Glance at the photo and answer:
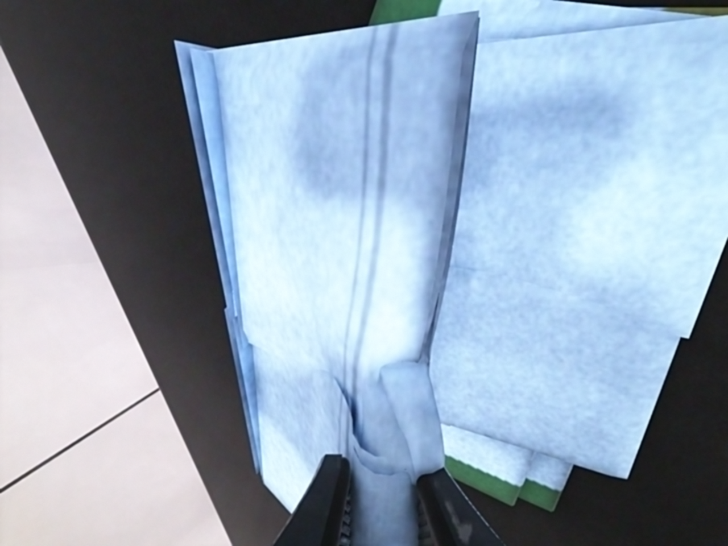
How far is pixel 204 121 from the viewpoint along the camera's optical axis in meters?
0.091

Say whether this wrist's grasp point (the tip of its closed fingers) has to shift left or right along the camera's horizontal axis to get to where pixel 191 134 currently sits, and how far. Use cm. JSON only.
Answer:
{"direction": "left", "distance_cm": 10.2}

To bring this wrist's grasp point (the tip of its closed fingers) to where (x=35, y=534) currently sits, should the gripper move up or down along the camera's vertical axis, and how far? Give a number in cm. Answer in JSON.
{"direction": "down", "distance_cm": 16.2}

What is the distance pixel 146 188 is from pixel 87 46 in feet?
0.293

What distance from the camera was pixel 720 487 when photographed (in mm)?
137

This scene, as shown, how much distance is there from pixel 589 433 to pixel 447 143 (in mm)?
131

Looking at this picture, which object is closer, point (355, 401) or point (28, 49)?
point (355, 401)

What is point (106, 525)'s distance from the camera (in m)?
0.337

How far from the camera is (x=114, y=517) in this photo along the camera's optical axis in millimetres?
342

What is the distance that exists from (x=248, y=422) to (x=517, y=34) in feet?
0.519

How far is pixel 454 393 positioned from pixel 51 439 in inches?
13.49

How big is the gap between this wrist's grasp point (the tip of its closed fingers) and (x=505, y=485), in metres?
0.127

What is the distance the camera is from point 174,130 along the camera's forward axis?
8.53 inches

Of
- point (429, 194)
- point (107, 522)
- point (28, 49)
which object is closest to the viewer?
point (429, 194)

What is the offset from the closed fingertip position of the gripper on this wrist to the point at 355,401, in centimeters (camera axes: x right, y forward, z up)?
(-0.5, 0.1, 2.0)

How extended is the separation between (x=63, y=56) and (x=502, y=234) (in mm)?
305

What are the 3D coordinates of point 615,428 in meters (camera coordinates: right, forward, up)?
(0.091, 0.132, -0.056)

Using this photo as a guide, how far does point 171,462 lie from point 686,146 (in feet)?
1.544

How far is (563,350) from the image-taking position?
0.129 metres

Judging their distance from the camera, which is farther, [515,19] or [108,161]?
[108,161]

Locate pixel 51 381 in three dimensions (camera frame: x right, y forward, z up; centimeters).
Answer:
(-25.9, 30.4, -9.0)

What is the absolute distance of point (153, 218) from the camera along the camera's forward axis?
0.863ft

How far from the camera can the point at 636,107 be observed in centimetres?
9.6

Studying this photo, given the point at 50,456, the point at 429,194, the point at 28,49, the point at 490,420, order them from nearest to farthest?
the point at 429,194 < the point at 490,420 < the point at 28,49 < the point at 50,456

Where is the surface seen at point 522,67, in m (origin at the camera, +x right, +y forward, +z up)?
(0.045, 0.104, 0.059)

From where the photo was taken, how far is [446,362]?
15.3 cm
